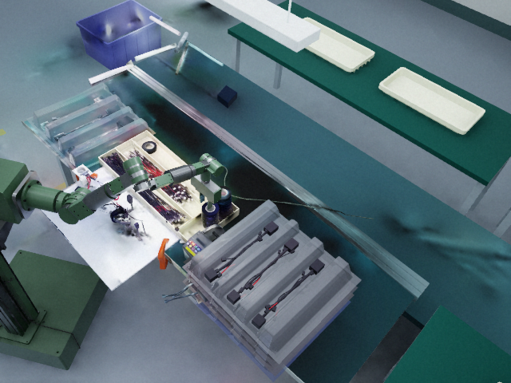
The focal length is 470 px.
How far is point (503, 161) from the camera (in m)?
2.63
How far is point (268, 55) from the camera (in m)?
3.16
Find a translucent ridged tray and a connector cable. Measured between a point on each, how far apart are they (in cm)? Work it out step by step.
Translucent ridged tray: pixel (326, 286), depth ≈ 173.6 cm
Connector cable: pixel (257, 321), depth ≈ 165.7 cm
Difference across the image ≈ 27.8 cm
Depth difference = 173.6 - 165.7 = 7.9 cm
Distance = √(difference across the image² + depth difference²) = √(27.8² + 7.9²) = 28.9 cm
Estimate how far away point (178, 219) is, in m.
2.16
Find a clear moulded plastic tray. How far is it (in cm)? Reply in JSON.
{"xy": [78, 139], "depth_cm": 241.1}
